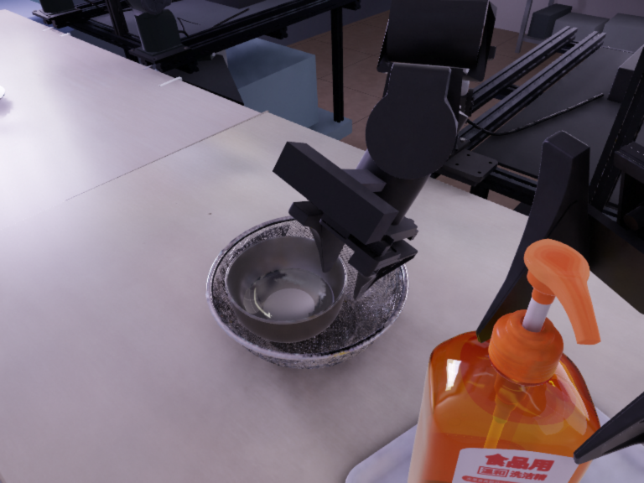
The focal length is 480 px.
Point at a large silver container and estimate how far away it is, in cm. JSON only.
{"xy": [360, 345], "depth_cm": 45.2}
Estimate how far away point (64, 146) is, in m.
0.943
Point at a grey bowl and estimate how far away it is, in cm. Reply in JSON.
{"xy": [256, 284], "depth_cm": 57.5}
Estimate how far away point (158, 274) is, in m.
0.643
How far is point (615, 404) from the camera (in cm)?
48.7
